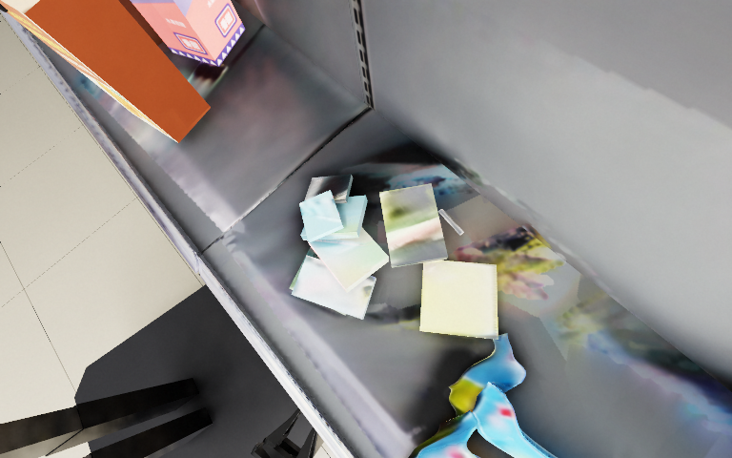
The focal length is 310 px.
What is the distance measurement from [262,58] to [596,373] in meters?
0.61

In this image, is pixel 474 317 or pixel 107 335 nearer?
pixel 474 317

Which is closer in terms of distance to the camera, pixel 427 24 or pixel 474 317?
pixel 427 24

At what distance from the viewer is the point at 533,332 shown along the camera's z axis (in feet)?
1.09

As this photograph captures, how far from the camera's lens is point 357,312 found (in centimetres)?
33.5

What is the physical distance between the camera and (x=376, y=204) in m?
0.40

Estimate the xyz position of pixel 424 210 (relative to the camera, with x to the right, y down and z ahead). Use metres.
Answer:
(0.066, -0.021, 0.346)

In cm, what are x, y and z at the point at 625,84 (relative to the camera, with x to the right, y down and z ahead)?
(15.1, -8.4, 17.9)

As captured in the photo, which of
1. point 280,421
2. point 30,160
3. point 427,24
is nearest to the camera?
point 427,24

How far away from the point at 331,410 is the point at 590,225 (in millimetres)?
318

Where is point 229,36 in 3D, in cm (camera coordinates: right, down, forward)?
(-22.2, -31.1, 49.9)

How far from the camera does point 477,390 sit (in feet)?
1.03

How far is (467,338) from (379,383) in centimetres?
10.8

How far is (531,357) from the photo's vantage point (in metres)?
0.33

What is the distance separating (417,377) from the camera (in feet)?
1.09

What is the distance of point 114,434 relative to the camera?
89.6 cm

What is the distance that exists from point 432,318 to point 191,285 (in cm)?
123.3

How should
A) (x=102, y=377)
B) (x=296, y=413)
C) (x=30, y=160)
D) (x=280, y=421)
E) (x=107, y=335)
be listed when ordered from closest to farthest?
(x=296, y=413) < (x=280, y=421) < (x=102, y=377) < (x=107, y=335) < (x=30, y=160)

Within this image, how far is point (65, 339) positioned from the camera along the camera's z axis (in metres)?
1.25

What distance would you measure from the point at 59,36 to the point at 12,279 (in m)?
1.73

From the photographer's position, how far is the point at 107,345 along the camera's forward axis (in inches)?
48.34

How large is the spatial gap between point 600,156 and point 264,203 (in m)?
0.36

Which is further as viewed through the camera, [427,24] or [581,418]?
[581,418]
